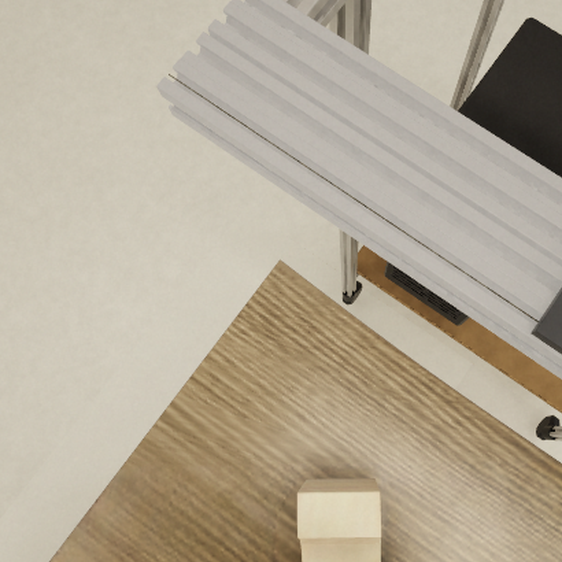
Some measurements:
Query: Checking: how far is the spot at pixel (324,466) from my camera right now?
Result: around 16.7 centimetres
Query: Which object, the spot at pixel (350,274) or the spot at pixel (291,318), has more distance to the camera?
Result: the spot at pixel (350,274)
Query: Quick check: how far is the spot at pixel (350,274) from the spot at pixel (365,251)?
Result: around 6.8 centimetres
Query: distance from camera to the spot at pixel (199,503)?
Result: around 17.0 centimetres
Query: Which is closer: the spot at pixel (538,336), the spot at pixel (365,251)?
Result: the spot at pixel (538,336)
Query: Estimate the distance that separates the spot at pixel (538,336) and the spot at pixel (187,405).
Result: around 15.0 centimetres
